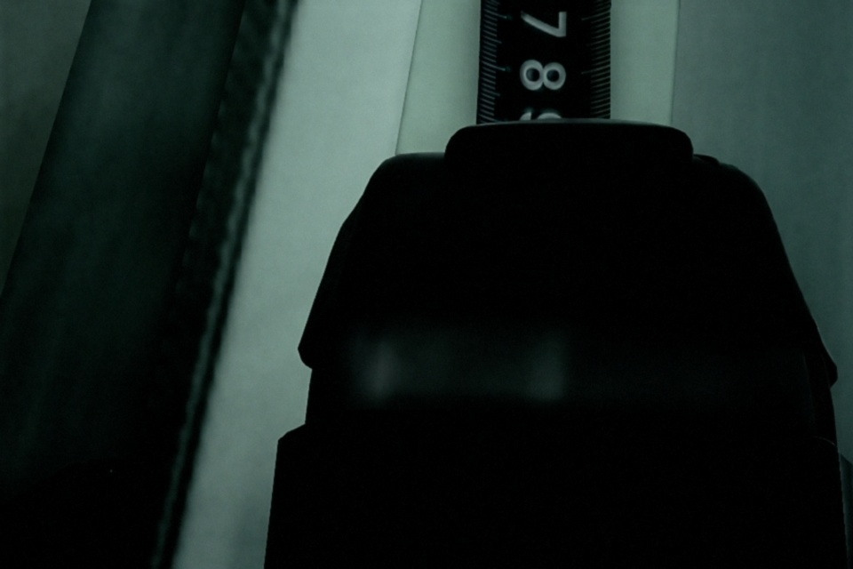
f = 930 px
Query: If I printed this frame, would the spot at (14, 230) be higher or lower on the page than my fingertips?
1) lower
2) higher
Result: 2
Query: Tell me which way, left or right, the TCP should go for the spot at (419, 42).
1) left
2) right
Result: 1
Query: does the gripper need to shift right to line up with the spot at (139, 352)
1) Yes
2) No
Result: 2
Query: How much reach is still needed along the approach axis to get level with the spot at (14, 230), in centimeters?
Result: 1.4 cm
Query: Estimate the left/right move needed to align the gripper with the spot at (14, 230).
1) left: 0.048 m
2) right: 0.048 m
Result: 1
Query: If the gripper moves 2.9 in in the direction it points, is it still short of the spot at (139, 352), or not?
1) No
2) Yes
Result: 1
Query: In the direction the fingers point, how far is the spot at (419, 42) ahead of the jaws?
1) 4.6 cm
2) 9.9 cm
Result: 2
